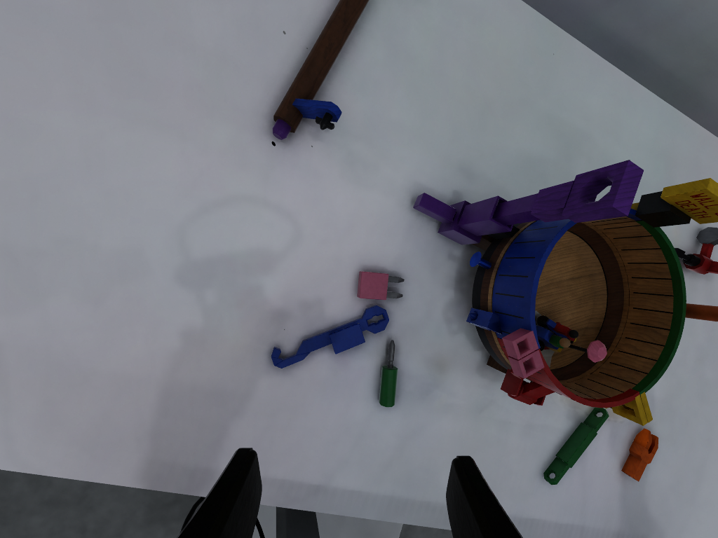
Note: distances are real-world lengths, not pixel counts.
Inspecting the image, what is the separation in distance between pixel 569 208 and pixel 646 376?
230mm

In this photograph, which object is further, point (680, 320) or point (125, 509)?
point (125, 509)

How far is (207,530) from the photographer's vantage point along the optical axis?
0.254 ft

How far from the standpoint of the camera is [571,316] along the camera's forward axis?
15.09 inches

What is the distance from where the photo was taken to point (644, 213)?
297mm

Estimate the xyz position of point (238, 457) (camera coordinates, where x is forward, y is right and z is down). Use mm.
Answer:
(98, -37, 58)

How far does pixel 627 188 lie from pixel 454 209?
0.174m

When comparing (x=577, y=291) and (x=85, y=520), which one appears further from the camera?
(x=85, y=520)

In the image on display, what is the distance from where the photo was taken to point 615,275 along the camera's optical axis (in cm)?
38.0

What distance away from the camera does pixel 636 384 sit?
1.052 ft

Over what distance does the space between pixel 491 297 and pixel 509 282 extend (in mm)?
27

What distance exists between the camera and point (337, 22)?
32.8cm

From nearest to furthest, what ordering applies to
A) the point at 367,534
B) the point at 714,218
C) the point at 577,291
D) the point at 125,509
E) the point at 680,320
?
the point at 714,218
the point at 680,320
the point at 577,291
the point at 367,534
the point at 125,509

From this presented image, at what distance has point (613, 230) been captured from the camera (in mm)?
348

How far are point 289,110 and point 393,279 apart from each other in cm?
20.7

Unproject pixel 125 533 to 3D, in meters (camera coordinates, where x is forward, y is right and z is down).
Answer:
(0.963, -0.705, 0.798)

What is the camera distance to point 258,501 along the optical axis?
105mm
